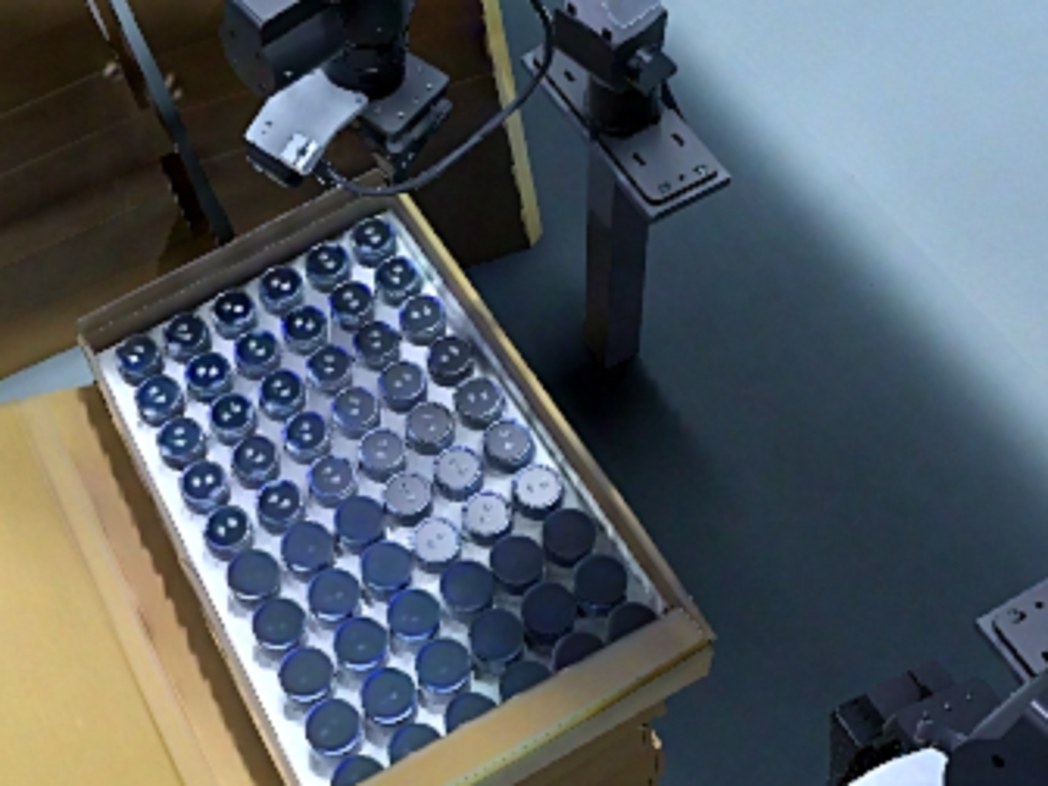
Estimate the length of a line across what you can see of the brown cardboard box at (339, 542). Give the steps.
True size ≈ 30.9 cm
Endpoints: (203, 613), (567, 424)
Apparent size = √((567 - 203)² + (613 - 424)²) = 410 px
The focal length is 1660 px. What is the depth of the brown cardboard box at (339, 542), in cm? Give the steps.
Depth = focal length · true size / apparent size = 1660 · 30.9 / 410 = 125.1 cm
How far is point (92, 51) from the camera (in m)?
1.66
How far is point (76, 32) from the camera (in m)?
1.63
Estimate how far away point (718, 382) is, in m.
1.74
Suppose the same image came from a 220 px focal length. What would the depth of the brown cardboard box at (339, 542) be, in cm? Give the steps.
Depth = focal length · true size / apparent size = 220 · 30.9 / 410 = 16.6 cm
